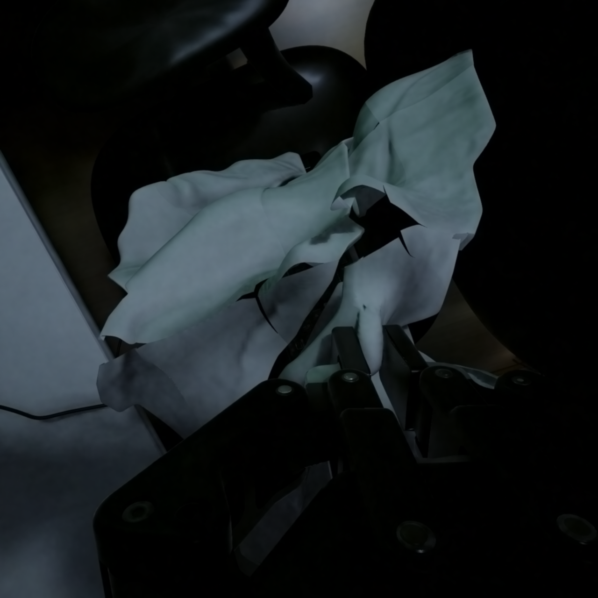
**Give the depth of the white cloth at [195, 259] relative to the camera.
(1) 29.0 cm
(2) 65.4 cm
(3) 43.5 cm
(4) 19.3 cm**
1

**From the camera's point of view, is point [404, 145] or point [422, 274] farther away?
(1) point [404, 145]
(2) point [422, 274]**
1

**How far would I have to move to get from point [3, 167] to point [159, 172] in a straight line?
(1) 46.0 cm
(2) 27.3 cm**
2

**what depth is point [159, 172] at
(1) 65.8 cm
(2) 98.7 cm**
1

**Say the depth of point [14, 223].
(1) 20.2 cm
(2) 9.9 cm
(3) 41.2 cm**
3

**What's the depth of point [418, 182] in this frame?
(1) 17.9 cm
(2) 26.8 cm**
2

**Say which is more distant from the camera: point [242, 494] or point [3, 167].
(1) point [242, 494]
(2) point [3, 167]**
2

